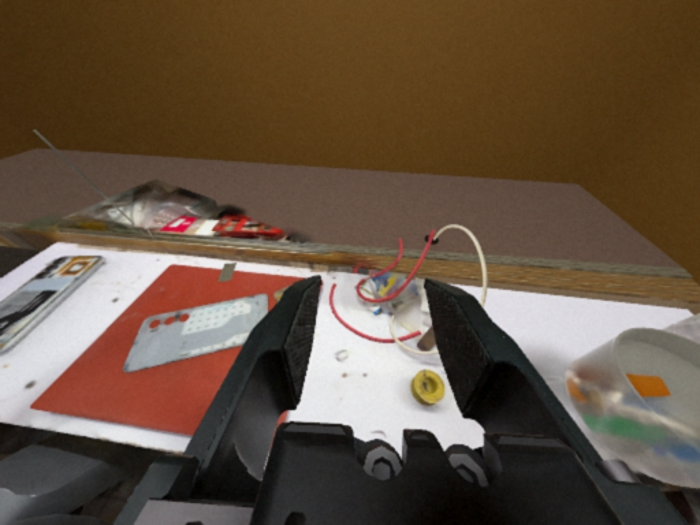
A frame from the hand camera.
Is it the yellow spool at 429,384 or the opened silver phone at 64,271 that's farther from the camera? Answer in a sentence.
Answer: For the yellow spool at 429,384 versus the opened silver phone at 64,271, the deeper object is the opened silver phone.
Give me the direct distance from the translucent plastic tub at 603,395 to the red mat at 179,388. Answer in a sentence.
Answer: The direct distance between the translucent plastic tub at 603,395 and the red mat at 179,388 works out to 16.4 inches.
At what distance from the camera does the grey phone back cover at 174,342 appear? Answer in a sentence.
Answer: The distance from the camera to the grey phone back cover at 174,342 comes out to 10.4 inches.
How far into the scene is the spot at pixel 60,295, counting from the camera? Answer in a sentence.
Answer: The spot at pixel 60,295 lies at roughly 11.9 inches from the camera.
Is the separation between the translucent plastic tub at 603,395 and the camera under 3 inches? Write 1 for yes and 0 for no.
Answer: 0
Estimate how far from the lens the red mat at 179,388 is. Answer in a sentence.
Answer: The distance from the camera to the red mat at 179,388 is 9.1 inches.
Estimate the distance from the camera to the spot at pixel 207,399. Answer in a sentence.
Answer: Seen from the camera, the spot at pixel 207,399 lies at a depth of 8.8 inches.
Say the depth of the spot at pixel 261,280. Answer in a sentence.
Answer: In camera coordinates, the spot at pixel 261,280 has a depth of 13.1 inches.
